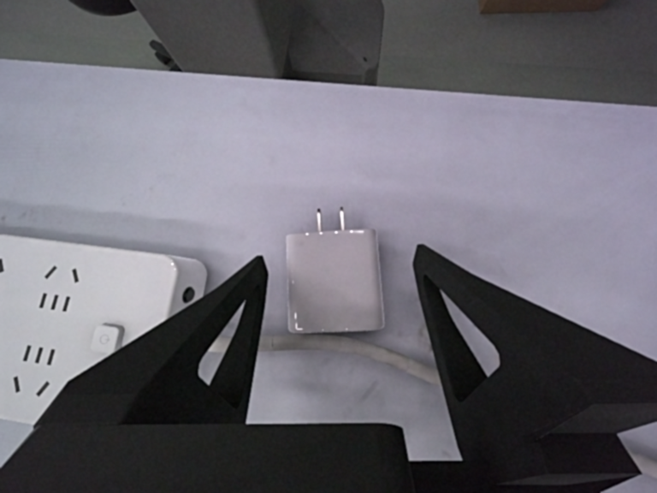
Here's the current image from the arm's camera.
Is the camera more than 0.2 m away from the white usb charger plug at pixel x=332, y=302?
No
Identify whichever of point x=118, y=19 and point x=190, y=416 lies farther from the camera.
Point x=118, y=19
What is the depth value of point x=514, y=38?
0.919 m
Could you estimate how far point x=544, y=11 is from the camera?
0.925 m
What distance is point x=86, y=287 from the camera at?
0.117 m
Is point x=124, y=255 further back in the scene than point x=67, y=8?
No
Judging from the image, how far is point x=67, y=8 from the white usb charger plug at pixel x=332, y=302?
1.861 m
